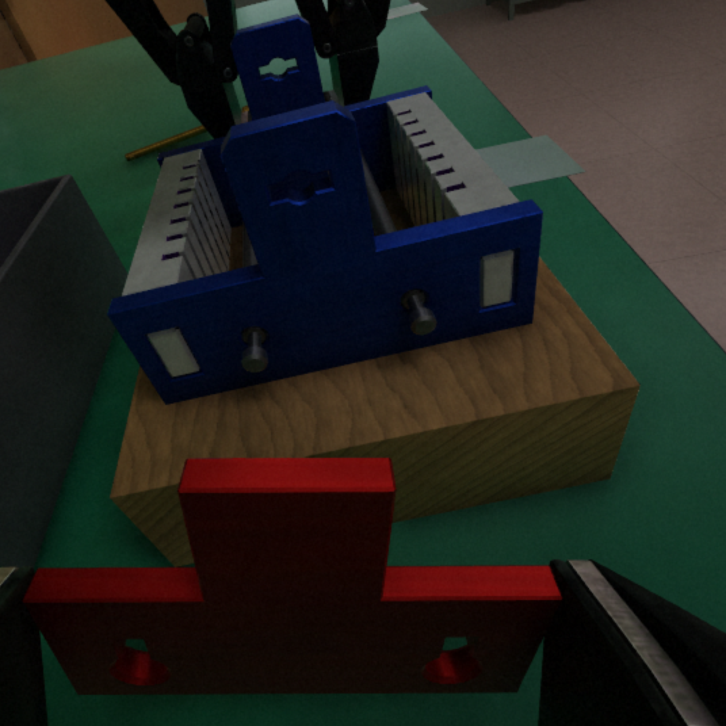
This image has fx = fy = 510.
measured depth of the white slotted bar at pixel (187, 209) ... 0.14 m
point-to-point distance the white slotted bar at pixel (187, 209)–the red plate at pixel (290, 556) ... 0.11 m
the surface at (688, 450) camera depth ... 0.15 m
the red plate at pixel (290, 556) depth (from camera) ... 0.05 m
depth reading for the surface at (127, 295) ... 0.11 m
